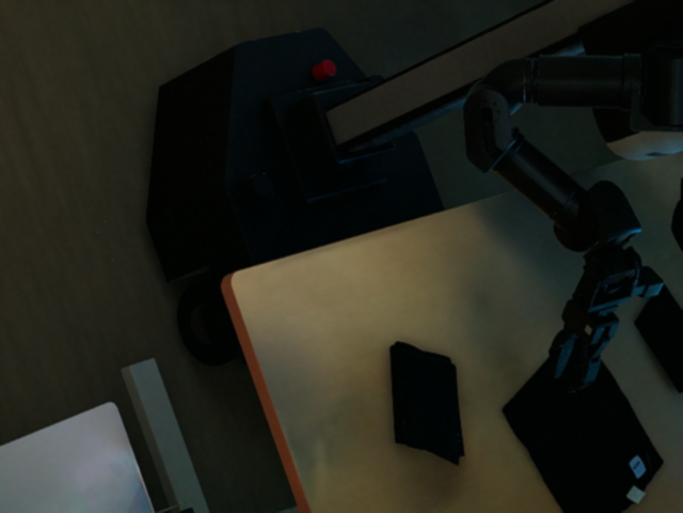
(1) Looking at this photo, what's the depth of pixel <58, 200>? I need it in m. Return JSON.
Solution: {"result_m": 4.69}
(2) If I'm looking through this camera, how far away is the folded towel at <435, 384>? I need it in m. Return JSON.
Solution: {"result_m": 4.12}
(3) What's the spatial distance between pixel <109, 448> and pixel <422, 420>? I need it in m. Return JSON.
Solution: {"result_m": 0.64}
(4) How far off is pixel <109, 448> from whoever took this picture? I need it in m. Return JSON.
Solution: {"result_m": 3.64}
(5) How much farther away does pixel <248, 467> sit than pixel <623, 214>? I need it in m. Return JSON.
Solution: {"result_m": 0.86}
